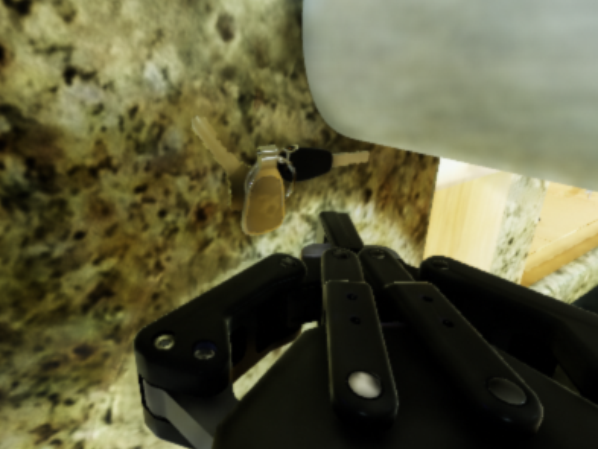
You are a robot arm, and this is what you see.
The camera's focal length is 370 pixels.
Question: Tell me how far into the scene the surface at <201, 69> sits, measured from the camera.
[A] 142 mm [B] 302 mm
Answer: [A]

Question: Which is closer to where the photo was taken from, the surface at <562, 90> or the surface at <73, 388>?
[A] the surface at <562, 90> [B] the surface at <73, 388>
Answer: [A]

Question: depth of the surface at <235, 204>
[A] 458 mm [B] 105 mm [C] 281 mm [D] 172 mm
Answer: [D]

Question: depth from camera for the surface at <165, 174>
[A] 317 mm [B] 148 mm [C] 69 mm
Answer: [B]

Question: From the camera, how far is the surface at <64, 364>?
[A] 630 mm [B] 308 mm [C] 150 mm [D] 73 mm
Answer: [C]

